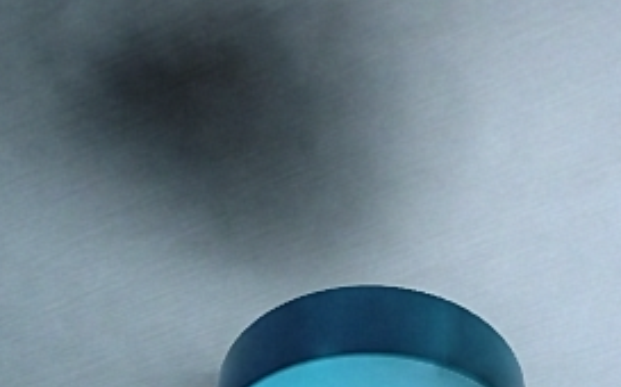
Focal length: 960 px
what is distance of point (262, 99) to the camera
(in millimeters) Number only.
169
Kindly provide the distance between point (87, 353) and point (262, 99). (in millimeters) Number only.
76
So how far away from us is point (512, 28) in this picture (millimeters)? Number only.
157
